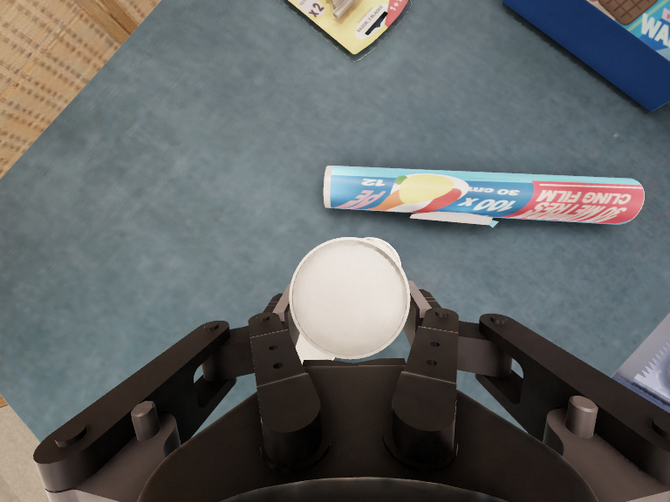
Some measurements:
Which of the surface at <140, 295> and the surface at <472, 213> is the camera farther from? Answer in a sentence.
The surface at <140, 295> is the more distant one.
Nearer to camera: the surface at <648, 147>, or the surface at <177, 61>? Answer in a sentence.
The closer one is the surface at <648, 147>.
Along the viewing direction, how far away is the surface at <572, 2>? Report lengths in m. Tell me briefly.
Roughly 0.284 metres.
